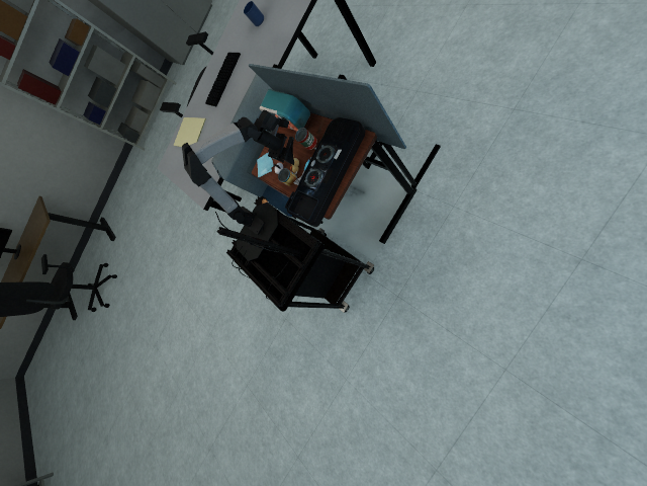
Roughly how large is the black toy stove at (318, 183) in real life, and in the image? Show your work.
Actual size ≈ 46.7 cm
Edges: (300, 219), (351, 119)
Apparent size = √((351 - 300)² + (219 - 119)²) = 112 px
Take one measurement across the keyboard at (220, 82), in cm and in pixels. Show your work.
Actual size ≈ 35.4 cm
Edges: (210, 105), (234, 52)
Apparent size = √((234 - 210)² + (105 - 52)²) = 58 px
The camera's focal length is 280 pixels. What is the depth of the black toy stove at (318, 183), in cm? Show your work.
Depth = focal length × actual size / apparent size = 280 × 46.7 / 112 = 116.8 cm
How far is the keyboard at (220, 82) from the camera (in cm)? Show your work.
Depth = focal length × actual size / apparent size = 280 × 35.4 / 58 = 170.9 cm
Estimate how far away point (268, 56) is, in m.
1.593
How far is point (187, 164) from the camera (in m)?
1.040
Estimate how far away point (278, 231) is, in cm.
136.1
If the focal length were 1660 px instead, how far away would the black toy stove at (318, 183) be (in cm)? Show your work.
Depth = focal length × actual size / apparent size = 1660 × 46.7 / 112 = 692.2 cm
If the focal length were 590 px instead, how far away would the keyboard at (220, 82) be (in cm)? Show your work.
Depth = focal length × actual size / apparent size = 590 × 35.4 / 58 = 360.1 cm
